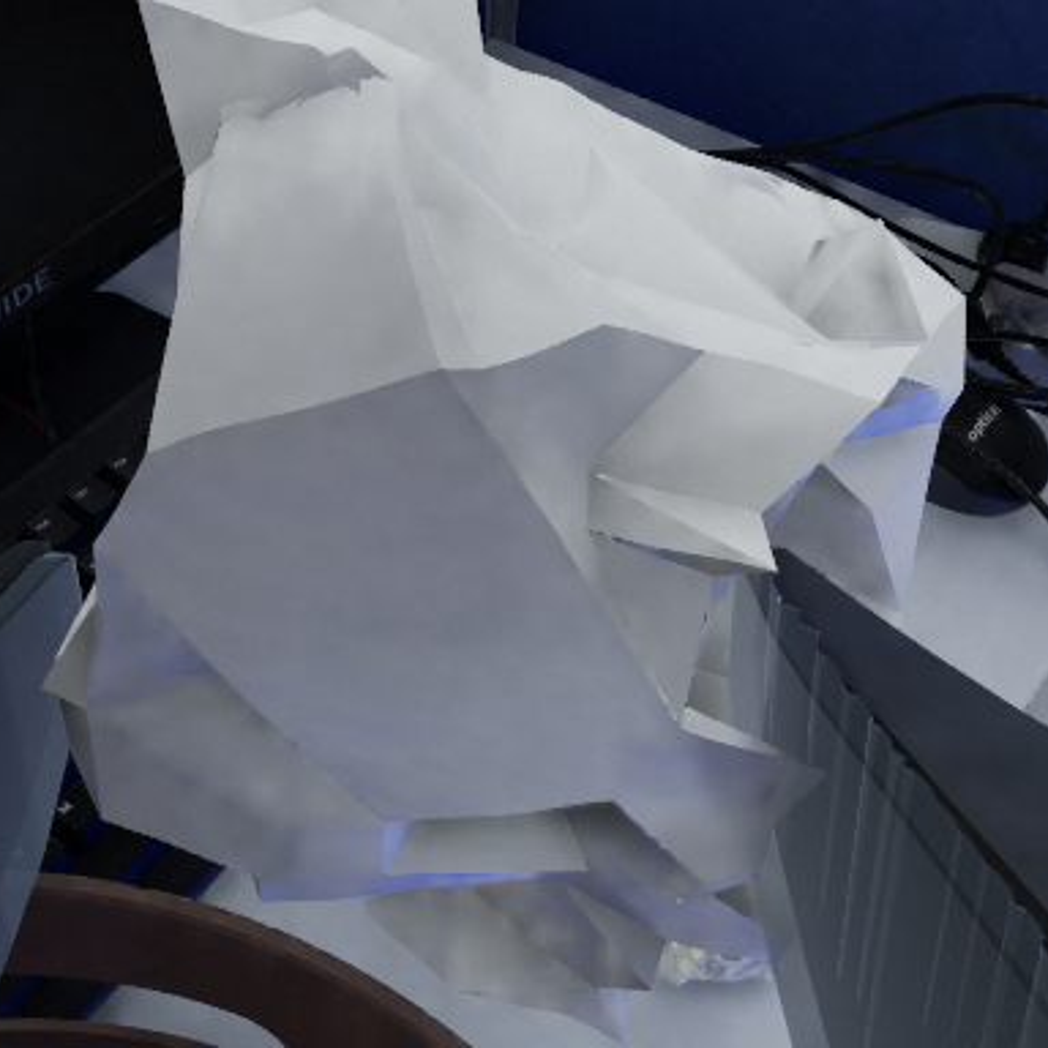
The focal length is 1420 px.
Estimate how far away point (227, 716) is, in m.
0.092
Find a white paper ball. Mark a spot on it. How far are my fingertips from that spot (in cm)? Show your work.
Where the fingertips would meet: at (409, 608), depth ≈ 11.0 cm
White paper ball: at (514, 678), depth ≈ 8.3 cm
Ahead = object depth − fingertip depth = 8.3 − 11.0 = -2.7 cm
Right of the fingertips ≈ 0.8 cm
Down from the fingertips ≈ 0.2 cm
Straight-line distance = √(ahead² + right² + down²) = √((-2.7)² + 0.8² + 0.2²) = 2.8 cm
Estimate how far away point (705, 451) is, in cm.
7.7
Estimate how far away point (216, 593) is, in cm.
7.9
